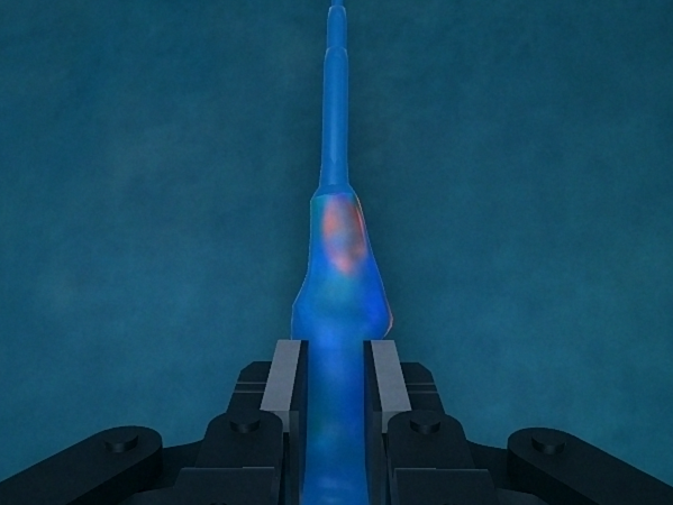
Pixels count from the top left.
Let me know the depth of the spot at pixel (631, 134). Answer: roughly 21.3 centimeters
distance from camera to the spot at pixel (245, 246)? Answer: roughly 20.3 centimeters
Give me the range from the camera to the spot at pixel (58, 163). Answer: roughly 20.9 centimeters
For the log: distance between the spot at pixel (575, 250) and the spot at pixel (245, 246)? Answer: roughly 9.3 centimeters
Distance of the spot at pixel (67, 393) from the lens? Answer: roughly 19.3 centimeters
